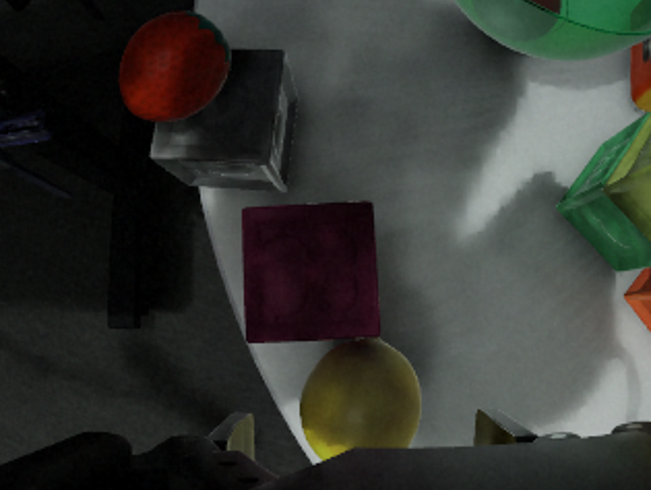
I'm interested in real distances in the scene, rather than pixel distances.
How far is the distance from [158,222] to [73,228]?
0.22 m

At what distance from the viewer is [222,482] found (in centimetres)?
6.4

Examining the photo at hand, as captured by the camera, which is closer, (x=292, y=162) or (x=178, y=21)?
(x=178, y=21)

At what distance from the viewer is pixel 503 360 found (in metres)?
0.23

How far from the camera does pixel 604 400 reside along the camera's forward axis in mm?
226

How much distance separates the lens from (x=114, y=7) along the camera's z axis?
1104 mm

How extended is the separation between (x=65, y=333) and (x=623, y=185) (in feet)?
3.67

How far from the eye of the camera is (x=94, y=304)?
1.00 metres

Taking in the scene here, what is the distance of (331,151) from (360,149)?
1.5cm

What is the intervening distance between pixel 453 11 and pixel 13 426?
4.122 feet

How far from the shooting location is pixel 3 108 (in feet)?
0.83

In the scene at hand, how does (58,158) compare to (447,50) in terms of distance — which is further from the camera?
(58,158)

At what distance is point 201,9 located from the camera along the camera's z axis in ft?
0.87

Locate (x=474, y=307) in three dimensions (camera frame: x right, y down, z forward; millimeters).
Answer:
(76, 32, 236)

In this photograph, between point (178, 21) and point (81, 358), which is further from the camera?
point (81, 358)

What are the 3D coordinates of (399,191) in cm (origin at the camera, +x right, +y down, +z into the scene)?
(3.8, -2.8, 24.5)

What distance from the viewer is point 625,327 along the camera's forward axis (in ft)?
0.76
